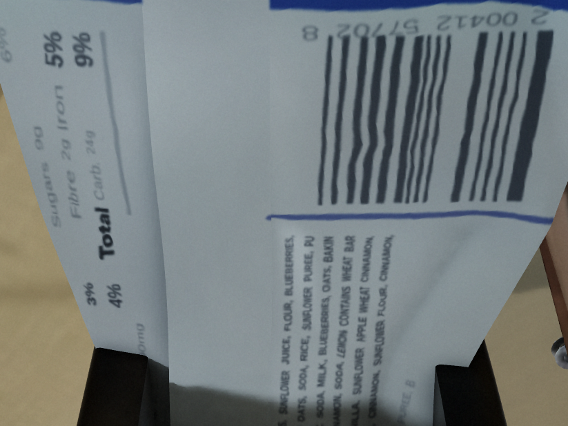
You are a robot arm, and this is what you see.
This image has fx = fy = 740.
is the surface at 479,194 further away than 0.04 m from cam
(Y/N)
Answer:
Y
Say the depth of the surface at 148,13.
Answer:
0.074 m
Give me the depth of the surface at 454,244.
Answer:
0.090 m
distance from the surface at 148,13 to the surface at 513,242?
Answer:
0.049 m
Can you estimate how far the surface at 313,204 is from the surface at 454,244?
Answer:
0.018 m
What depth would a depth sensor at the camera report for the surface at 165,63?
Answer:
0.075 m
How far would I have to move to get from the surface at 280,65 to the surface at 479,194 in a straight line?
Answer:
0.028 m
